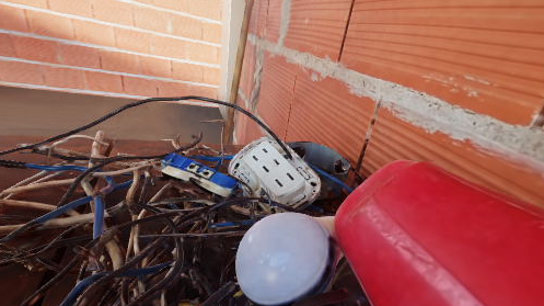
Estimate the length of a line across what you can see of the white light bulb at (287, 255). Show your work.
Physical span ≈ 5.4 cm
Edge pixels: (278, 213), (298, 301)
Span in pixels = √((298 - 278)² + (301 - 213)²) = 90 px
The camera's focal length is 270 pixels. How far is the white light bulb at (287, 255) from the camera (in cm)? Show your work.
Distance = focal length × physical span / span in pixels = 270 × 5.4 / 90 = 16.2 cm
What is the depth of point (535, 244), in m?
0.089
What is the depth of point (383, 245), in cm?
12.8
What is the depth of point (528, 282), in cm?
8.1
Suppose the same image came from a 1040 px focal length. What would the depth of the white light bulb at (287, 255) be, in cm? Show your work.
Distance = focal length × physical span / span in pixels = 1040 × 5.4 / 90 = 62.4 cm
